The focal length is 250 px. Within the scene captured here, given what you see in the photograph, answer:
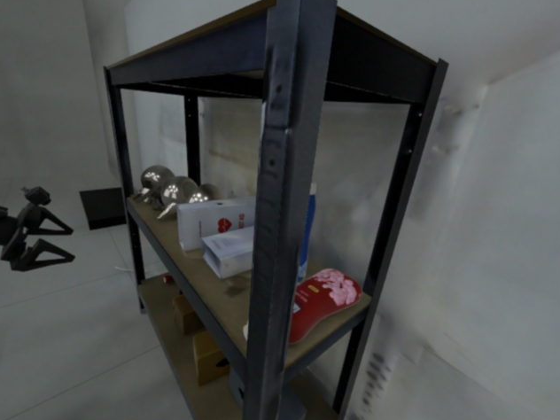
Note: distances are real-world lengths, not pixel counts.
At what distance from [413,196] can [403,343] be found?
332 mm

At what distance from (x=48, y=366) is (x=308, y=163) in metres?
1.23

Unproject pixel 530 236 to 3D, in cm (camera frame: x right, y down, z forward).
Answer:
(37.0, 3.9, 36.4)

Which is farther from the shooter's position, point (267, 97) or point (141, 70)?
point (141, 70)

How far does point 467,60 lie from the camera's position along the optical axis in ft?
1.25

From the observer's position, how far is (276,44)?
0.681 feet

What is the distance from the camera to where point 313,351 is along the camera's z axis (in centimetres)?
41.9

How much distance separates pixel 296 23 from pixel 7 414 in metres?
1.26

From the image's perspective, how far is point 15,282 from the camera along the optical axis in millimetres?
1250

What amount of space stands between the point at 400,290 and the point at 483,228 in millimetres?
204

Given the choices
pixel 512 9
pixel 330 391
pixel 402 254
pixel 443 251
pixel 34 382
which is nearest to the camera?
pixel 512 9

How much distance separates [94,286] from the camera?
1269 mm

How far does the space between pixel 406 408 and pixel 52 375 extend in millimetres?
1126

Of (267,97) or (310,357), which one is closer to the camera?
(267,97)

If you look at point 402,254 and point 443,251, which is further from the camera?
point 402,254

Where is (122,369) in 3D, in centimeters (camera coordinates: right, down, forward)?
(-57.3, 57.9, 89.5)

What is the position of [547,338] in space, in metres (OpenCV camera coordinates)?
(0.402, 0.193, 0.370)

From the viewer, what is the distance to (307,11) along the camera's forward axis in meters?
0.19

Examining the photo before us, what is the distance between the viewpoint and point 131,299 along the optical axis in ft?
3.98

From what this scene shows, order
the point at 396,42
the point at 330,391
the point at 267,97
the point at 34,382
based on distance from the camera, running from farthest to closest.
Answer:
the point at 34,382 → the point at 330,391 → the point at 396,42 → the point at 267,97

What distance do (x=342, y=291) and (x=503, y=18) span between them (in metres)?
0.48

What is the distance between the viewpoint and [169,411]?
0.79m

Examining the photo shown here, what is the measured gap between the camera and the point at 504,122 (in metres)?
0.36
